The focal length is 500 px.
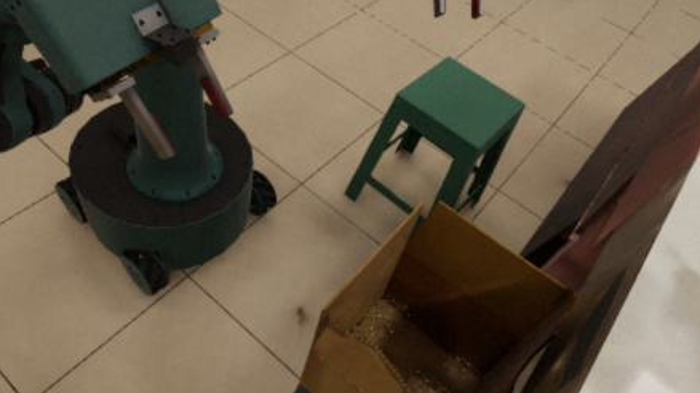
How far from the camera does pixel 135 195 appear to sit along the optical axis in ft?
4.014

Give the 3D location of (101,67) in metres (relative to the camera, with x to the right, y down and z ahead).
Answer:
(-0.189, -0.098, 0.368)

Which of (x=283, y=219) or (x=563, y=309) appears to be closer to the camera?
(x=563, y=309)

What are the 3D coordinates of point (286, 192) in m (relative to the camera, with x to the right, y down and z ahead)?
(-0.215, -0.013, 1.665)

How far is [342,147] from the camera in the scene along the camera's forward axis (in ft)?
6.060

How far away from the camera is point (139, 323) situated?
4.215 feet

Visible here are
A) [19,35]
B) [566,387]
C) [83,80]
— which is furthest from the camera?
[566,387]

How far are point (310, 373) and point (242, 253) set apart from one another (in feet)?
2.603

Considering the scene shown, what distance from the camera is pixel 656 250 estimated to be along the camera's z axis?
62.4 cm

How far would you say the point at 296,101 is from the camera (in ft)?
6.403

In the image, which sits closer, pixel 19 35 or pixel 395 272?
pixel 19 35

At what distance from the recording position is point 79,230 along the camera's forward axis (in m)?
1.414

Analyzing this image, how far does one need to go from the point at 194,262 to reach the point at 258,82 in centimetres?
89.6

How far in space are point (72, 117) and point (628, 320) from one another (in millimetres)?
1739

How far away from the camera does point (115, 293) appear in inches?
52.03

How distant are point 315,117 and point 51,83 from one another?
55.50 inches

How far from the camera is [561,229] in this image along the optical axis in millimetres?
1409
